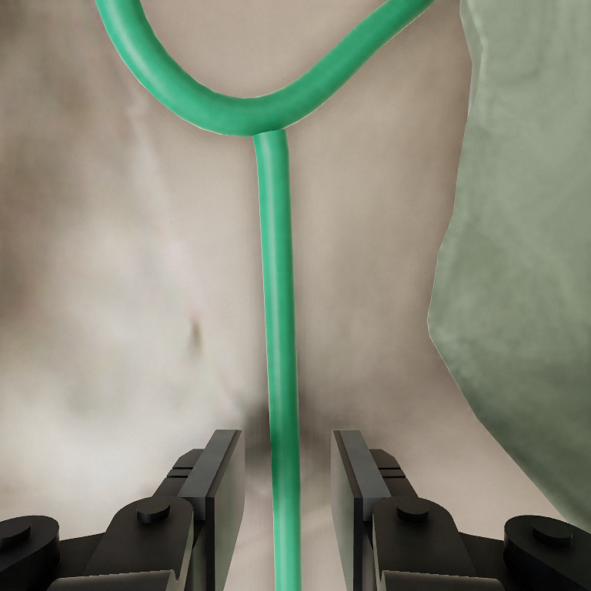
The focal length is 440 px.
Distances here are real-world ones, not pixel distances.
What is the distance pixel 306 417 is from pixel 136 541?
65 millimetres

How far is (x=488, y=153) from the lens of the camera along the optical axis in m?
0.09

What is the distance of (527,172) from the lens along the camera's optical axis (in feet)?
0.29

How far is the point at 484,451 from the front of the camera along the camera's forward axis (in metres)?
0.13

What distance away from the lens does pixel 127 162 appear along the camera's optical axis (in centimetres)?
11.0

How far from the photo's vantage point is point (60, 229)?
10.9 centimetres

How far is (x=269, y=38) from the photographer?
11.4 cm

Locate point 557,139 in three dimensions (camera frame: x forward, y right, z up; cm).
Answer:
(8.8, 5.2, 3.1)

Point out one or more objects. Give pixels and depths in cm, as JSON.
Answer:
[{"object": "green plastic hanger", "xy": [282, 352], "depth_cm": 9.7}]

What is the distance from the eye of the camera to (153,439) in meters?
0.12

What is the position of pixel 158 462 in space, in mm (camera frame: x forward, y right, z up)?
(116, -36, -44)

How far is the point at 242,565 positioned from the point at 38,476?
0.195ft

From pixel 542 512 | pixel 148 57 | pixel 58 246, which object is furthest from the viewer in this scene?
pixel 542 512

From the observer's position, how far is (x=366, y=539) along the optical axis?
7.2 cm

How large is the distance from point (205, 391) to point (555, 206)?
0.299 ft

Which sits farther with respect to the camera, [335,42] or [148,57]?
[335,42]

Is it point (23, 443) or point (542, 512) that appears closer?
point (23, 443)

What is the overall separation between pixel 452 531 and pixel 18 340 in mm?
106
